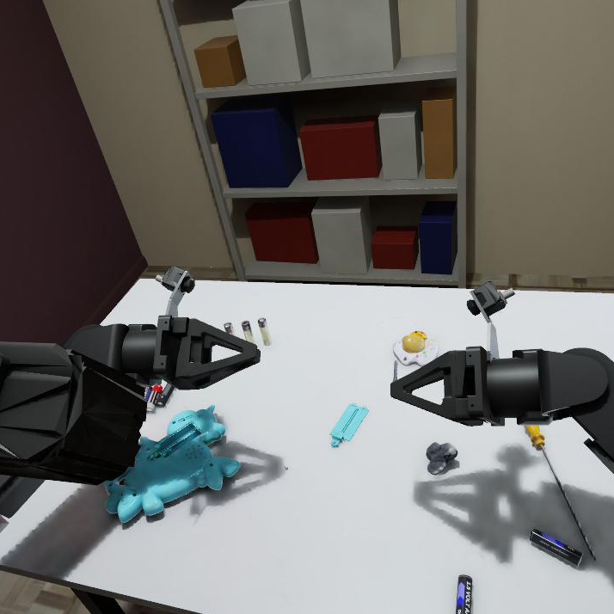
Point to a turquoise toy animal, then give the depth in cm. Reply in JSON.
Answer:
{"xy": [191, 457], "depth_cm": 73.3}

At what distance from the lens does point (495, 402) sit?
52.5 cm

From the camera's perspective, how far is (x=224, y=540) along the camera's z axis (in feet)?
2.16

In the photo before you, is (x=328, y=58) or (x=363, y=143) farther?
(x=363, y=143)

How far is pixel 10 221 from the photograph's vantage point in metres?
2.20

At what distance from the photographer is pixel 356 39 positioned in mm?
1929

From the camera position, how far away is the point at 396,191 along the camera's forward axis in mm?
2182

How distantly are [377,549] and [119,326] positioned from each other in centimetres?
37.4

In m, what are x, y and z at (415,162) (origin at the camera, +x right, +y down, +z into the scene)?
(0.416, -0.551, 2.173)

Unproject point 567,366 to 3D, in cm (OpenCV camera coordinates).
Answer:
(22.5, 5.2, 49.1)

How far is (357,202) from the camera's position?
7.830 ft

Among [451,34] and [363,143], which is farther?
[363,143]

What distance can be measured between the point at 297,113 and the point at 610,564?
208.4cm

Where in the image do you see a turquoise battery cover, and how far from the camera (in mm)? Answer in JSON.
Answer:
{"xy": [342, 426], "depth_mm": 765}

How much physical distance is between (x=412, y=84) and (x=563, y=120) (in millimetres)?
565

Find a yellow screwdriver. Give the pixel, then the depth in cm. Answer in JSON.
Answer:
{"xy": [535, 433], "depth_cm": 68.8}

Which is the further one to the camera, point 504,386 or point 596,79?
point 596,79

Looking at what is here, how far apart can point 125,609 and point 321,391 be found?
115.8cm

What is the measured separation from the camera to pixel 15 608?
1.63m

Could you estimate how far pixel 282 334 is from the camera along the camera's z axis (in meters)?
0.95
